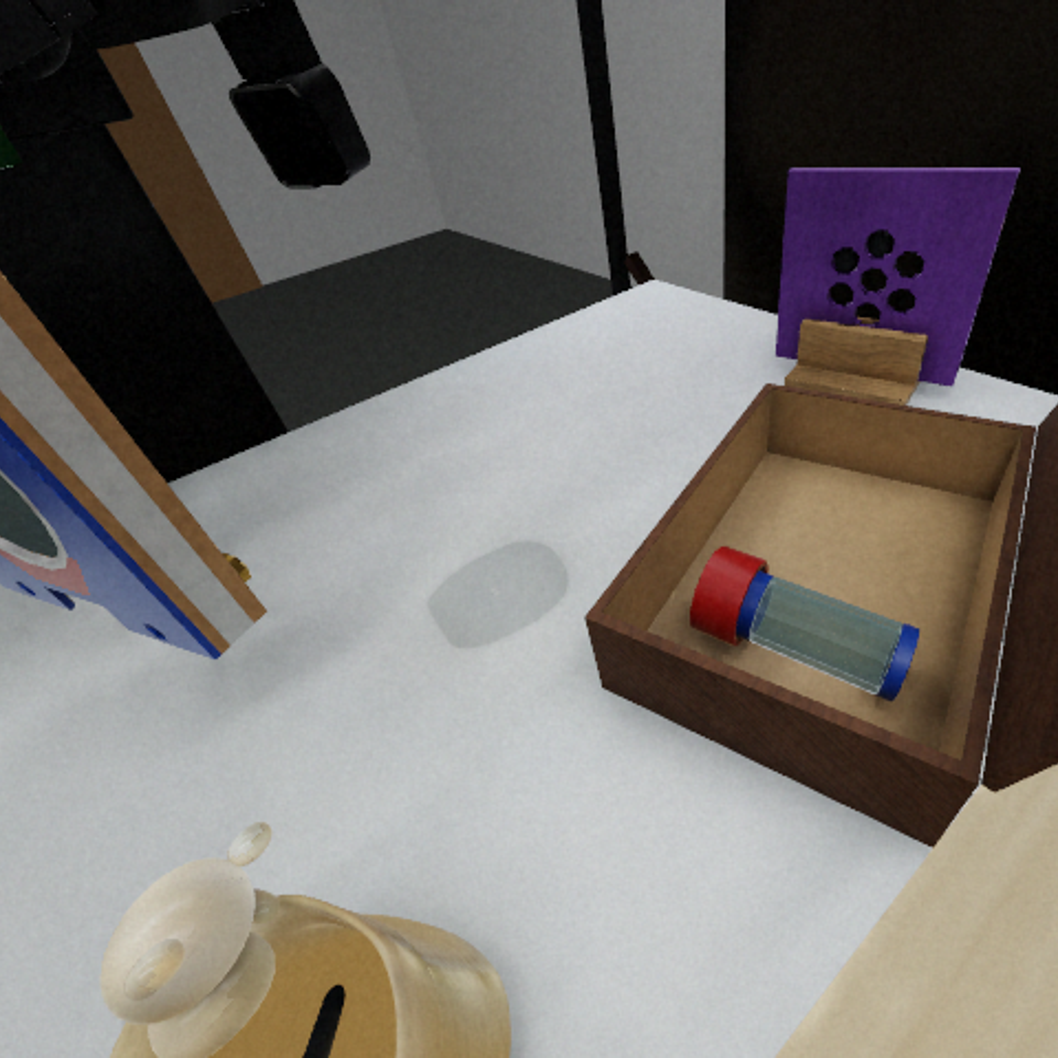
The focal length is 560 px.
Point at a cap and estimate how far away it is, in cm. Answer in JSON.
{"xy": [717, 620], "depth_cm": 23.3}
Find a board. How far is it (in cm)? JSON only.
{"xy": [964, 230], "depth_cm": 32.4}
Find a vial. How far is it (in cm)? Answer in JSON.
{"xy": [779, 607], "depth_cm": 22.7}
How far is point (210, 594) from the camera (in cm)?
20.5
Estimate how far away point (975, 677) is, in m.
0.18
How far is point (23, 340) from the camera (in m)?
0.15
